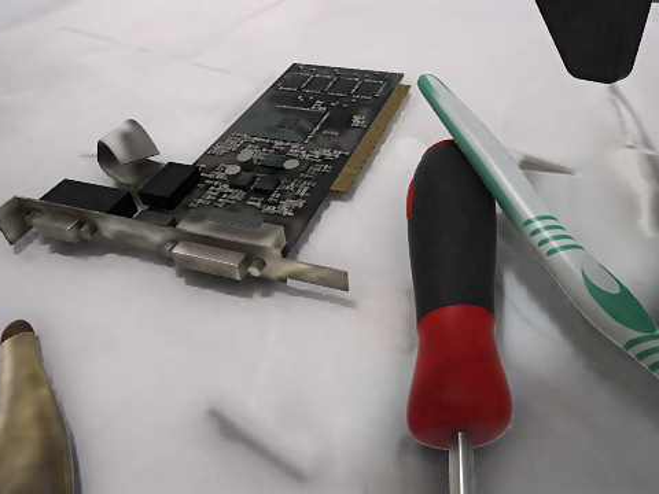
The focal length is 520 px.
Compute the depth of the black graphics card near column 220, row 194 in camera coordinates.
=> Approximately 20.9 cm.
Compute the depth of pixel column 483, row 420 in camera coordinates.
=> Approximately 11.5 cm.
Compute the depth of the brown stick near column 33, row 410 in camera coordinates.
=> Approximately 14.0 cm.
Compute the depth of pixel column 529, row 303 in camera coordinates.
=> Approximately 16.1 cm.
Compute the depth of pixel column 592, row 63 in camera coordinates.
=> Approximately 9.1 cm.
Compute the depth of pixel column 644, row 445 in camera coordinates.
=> Approximately 12.6 cm.
